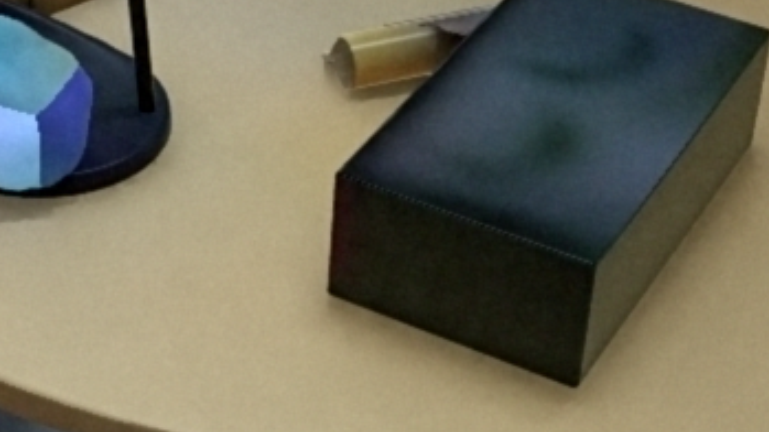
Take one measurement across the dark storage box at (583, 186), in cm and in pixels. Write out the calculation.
True size ≈ 15.4 cm
Edge pixels: (428, 75), (674, 251)
Size in the image = √((674 − 428)² + (251 − 75)²) = 302 px
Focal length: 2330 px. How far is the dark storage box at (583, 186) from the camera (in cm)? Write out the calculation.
Distance = focal length × true size / size in the image = 2330 × 15.4 / 302 = 118.8 cm
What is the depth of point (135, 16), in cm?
125.3
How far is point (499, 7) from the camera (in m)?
1.267
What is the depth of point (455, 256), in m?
1.121
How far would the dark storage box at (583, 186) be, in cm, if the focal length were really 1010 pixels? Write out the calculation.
Distance = focal length × true size / size in the image = 1010 × 15.4 / 302 = 51.5 cm
